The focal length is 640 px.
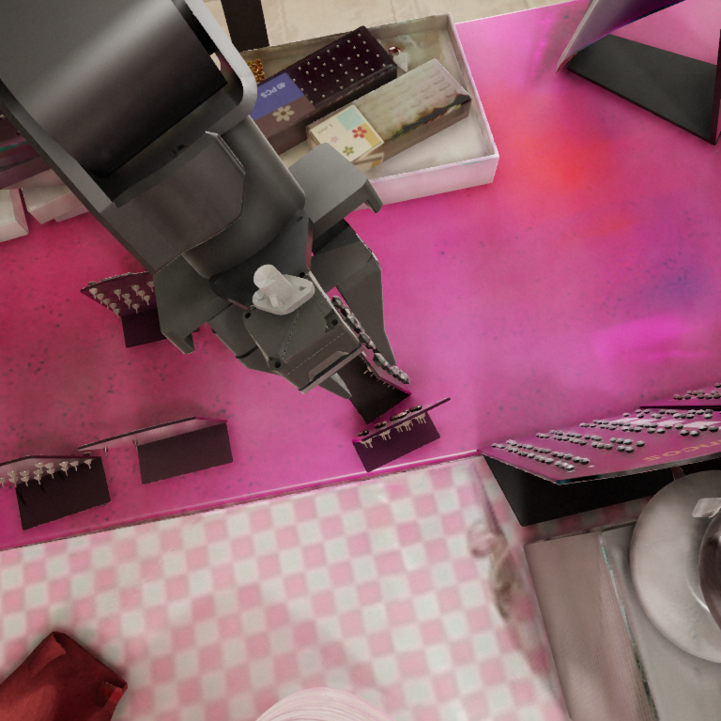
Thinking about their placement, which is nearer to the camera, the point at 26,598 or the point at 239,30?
the point at 26,598

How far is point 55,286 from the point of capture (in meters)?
0.470

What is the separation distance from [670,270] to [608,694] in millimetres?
299

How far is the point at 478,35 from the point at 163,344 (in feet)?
1.185

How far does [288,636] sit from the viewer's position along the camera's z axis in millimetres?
394

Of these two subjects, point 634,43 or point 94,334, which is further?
point 634,43

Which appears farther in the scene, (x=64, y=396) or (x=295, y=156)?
(x=295, y=156)

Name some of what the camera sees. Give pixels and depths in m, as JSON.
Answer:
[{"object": "large black stud display", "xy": [572, 466], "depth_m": 0.270}, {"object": "rectangular case", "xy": [430, 105], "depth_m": 0.465}, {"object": "black earring display stand", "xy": [191, 434], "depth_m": 0.431}]

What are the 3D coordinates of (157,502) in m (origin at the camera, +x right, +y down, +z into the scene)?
(-0.133, 0.093, 0.420)

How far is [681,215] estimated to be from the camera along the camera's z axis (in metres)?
0.479

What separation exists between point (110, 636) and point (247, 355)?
0.240 metres

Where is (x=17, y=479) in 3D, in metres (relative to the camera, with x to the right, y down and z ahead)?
(-0.206, 0.071, 0.386)

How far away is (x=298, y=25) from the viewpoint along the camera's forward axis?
6.022 ft

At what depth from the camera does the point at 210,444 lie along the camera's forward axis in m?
0.429

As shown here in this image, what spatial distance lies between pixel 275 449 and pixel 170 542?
0.089 meters

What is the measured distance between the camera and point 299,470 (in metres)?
0.425

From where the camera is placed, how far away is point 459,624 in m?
0.394

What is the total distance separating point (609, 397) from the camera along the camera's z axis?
43.6cm
